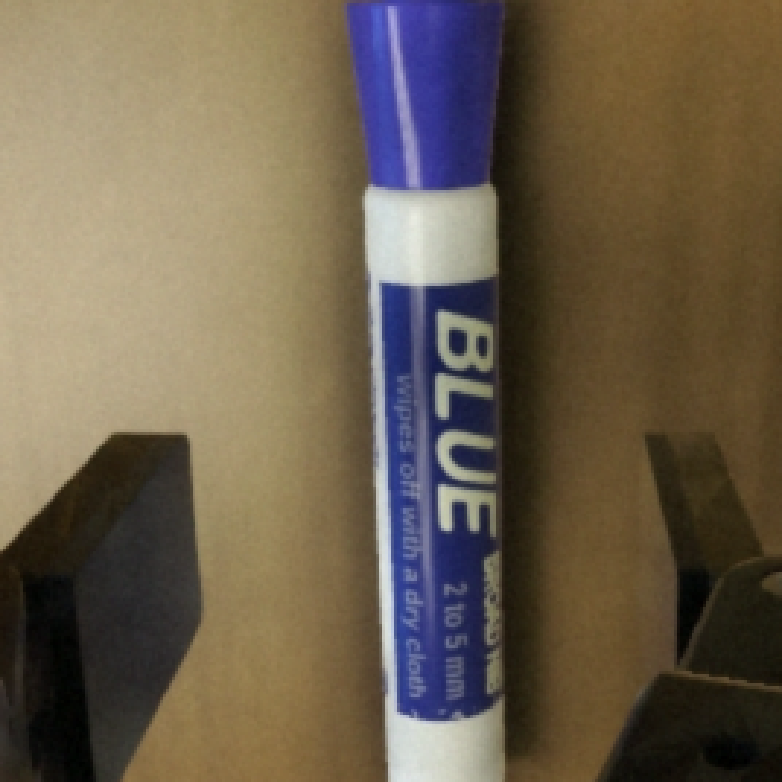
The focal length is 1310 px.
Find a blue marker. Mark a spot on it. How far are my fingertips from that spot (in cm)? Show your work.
Where the fingertips would meet: at (419, 516), depth ≈ 14.1 cm
Blue marker: at (433, 544), depth ≈ 17.6 cm
Forward = object depth − fingertip depth = 17.6 − 14.1 = 3.5 cm
Right of the fingertips ≈ -0.1 cm
Down from the fingertips ≈ 0.7 cm
Distance = √(forward² + right² + down²) = √(3.5² + (-0.1)² + 0.7²) = 3.6 cm
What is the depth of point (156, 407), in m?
0.19
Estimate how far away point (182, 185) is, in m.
0.18
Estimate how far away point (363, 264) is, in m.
0.18
